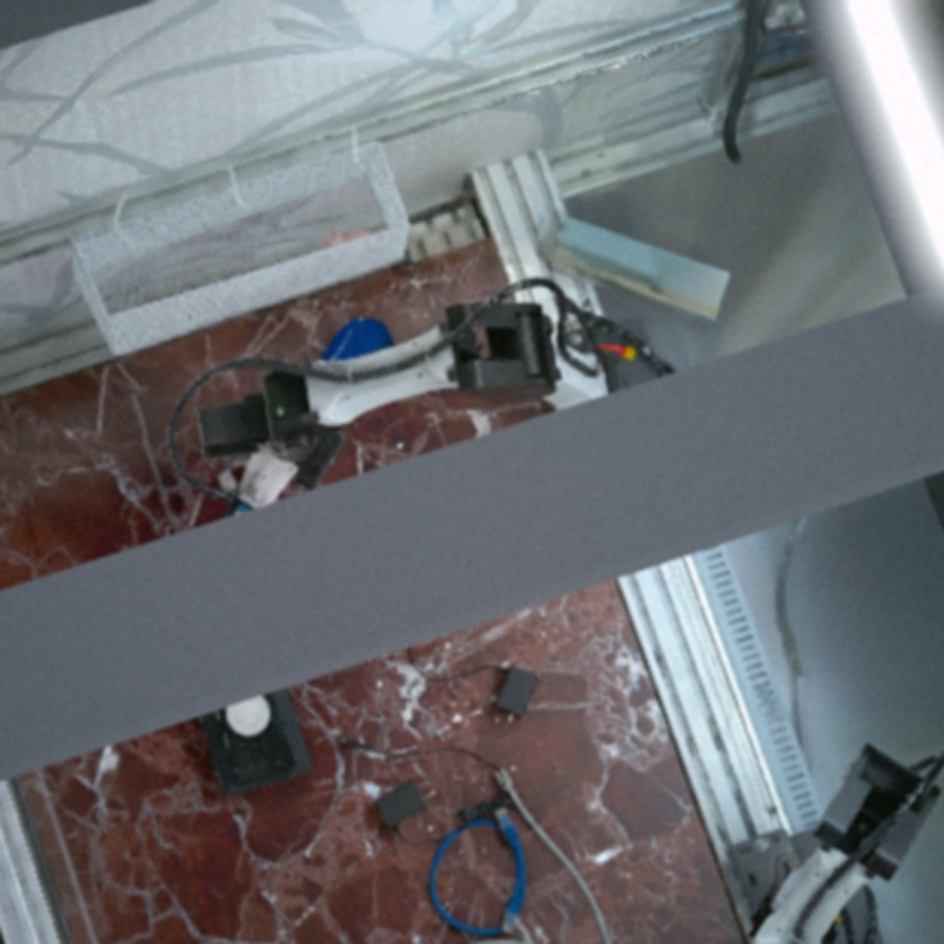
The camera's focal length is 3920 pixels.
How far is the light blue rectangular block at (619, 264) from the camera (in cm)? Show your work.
Actual size ≈ 19.6 cm
Edge pixels: (557, 243), (721, 299)
Size in the image = √((721 − 557)² + (299 − 243)²) = 173 px
Depth = focal length × actual size ÷ size in the image = 3920 × 19.6 ÷ 173 = 444.1 cm
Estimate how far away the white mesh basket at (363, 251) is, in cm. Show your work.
Actual size ≈ 35.5 cm
Edge pixels: (79, 289), (394, 182)
Size in the image = √((394 − 79)² + (289 − 182)²) = 333 px
Depth = focal length × actual size ÷ size in the image = 3920 × 35.5 ÷ 333 = 417.9 cm
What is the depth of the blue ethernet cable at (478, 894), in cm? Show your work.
Actual size ≈ 12.7 cm
Edge pixels: (470, 821), (483, 934)
Size in the image = √((483 − 470)² + (934 − 821)²) = 114 px
Depth = focal length × actual size ÷ size in the image = 3920 × 12.7 ÷ 114 = 436.7 cm
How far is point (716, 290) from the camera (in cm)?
442.4
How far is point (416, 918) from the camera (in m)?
4.313
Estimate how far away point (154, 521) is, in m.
4.386
